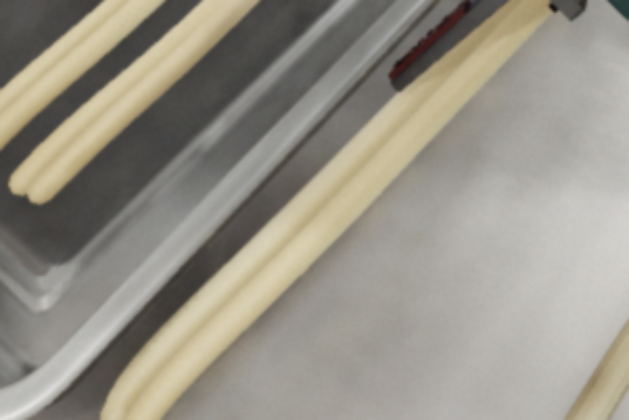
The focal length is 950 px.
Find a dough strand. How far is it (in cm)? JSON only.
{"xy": [515, 24], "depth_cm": 38.1}
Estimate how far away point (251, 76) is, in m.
0.398
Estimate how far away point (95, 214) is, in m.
0.371
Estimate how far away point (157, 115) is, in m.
0.394
